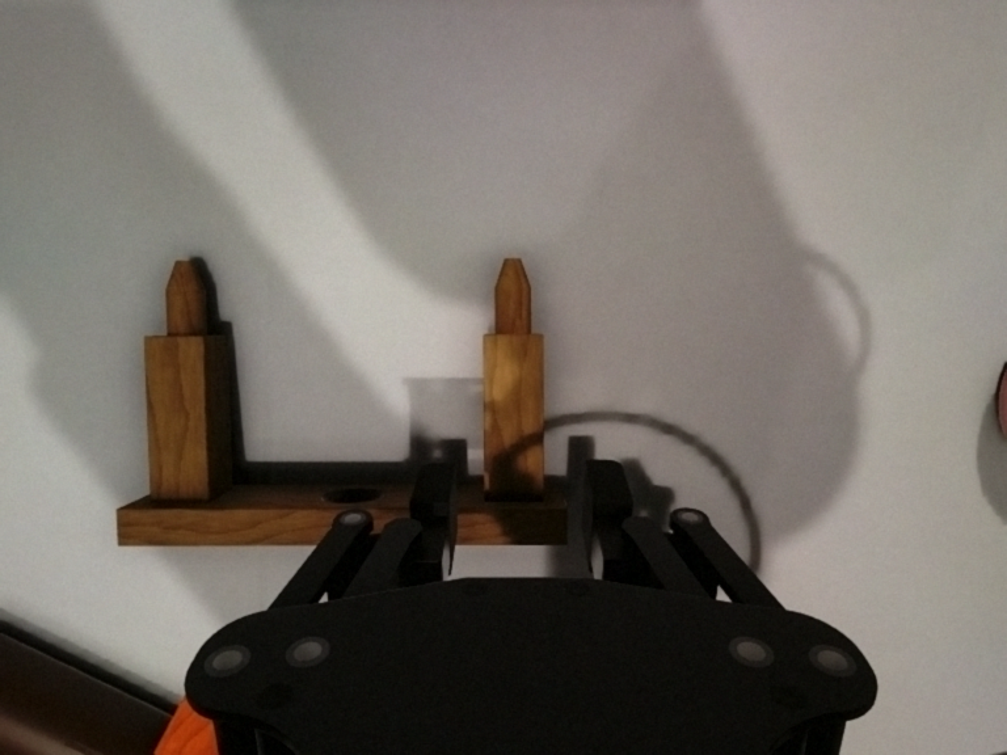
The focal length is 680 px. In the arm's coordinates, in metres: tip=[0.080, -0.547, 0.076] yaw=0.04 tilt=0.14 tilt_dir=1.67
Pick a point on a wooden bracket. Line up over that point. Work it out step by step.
Wooden bracket: pixel (188, 362)
Where the gripper would land: (517, 461)
Error right in the picture ≈ -0.087 m
Error up in the picture ≈ 0.026 m
Picture right, in the arm's axes = (cos(yaw), sin(yaw)) = (cos(0.04), sin(0.04)) = (0.999, 0.040)
Picture up, in the arm's axes = (-sin(yaw), cos(yaw)) = (-0.040, 0.999)
Move = error right * picture right + error up * picture up = -0.087 * (0.999, 0.040) + 0.026 * (-0.040, 0.999) = (-0.088, 0.022) m
Target = tip + move = (0.080, -0.547) + (-0.088, 0.022) = (-0.008, -0.525) m
Length of the move = sqrt((-0.088)^2 + 0.022^2) = 0.091 m
Already lined up (within 0.02 m)? 0.091 >= 0.02, so no
